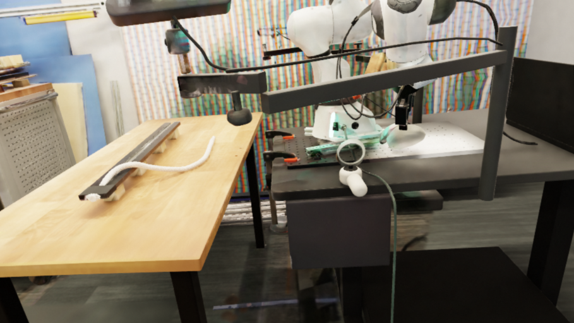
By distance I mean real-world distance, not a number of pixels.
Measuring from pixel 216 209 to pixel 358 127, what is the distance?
522 millimetres

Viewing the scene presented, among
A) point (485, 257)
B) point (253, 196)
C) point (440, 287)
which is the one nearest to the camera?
point (440, 287)

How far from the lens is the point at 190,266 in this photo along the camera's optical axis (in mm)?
651

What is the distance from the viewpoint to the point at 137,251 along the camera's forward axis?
0.683m

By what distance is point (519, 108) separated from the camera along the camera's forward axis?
1164 millimetres

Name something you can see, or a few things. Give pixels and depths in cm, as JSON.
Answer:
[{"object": "long black grooved rail", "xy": [156, 143], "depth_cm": 117.2}, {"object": "controller", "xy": [351, 170], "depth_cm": 88.2}, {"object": "white rope", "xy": [196, 164], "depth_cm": 108.9}]

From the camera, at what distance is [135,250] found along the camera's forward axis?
0.686 metres

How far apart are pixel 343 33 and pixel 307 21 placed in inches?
4.22

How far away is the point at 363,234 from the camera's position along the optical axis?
0.922 metres

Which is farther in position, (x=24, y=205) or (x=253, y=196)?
(x=253, y=196)

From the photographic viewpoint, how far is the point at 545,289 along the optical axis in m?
1.301

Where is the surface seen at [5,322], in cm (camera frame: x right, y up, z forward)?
(-65.7, -37.6, 80.4)

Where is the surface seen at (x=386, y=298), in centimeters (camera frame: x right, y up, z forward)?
(35.9, -49.5, 130.0)

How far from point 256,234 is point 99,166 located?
0.939 metres

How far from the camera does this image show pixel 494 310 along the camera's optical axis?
47.88 inches

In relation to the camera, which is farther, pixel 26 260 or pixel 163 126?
pixel 163 126

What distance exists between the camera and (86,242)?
0.726m

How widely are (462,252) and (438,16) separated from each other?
107.7cm
